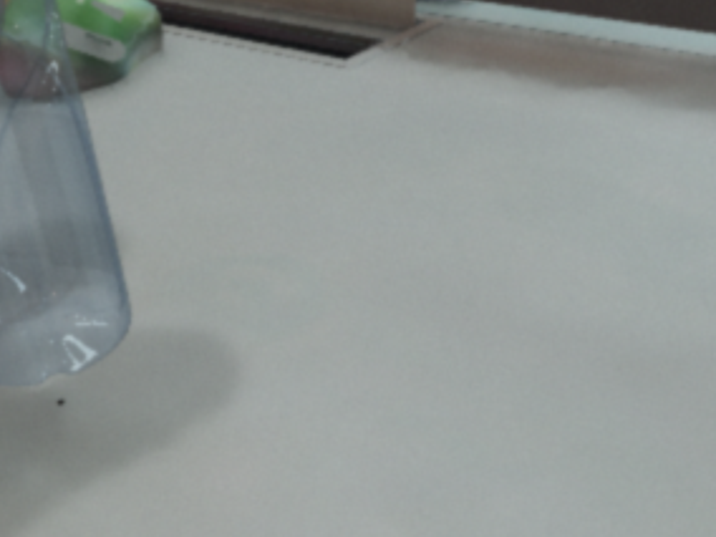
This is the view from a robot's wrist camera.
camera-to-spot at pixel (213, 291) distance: 40 cm
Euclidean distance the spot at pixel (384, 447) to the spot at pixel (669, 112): 36 cm
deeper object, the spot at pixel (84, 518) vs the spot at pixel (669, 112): the spot at pixel (669, 112)
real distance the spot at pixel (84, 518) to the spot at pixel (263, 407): 8 cm
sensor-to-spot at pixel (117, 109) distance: 61 cm
